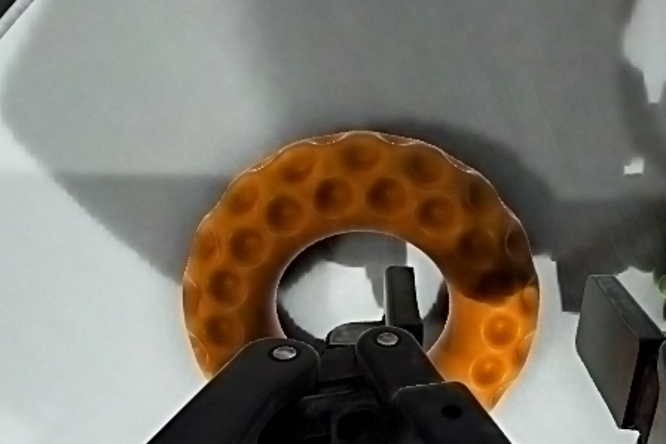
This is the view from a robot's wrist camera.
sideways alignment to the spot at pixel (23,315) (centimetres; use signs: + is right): -13
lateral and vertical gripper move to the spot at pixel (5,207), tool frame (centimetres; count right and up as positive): [-12, 2]
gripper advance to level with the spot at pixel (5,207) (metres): 0.01
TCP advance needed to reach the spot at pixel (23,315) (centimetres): 1
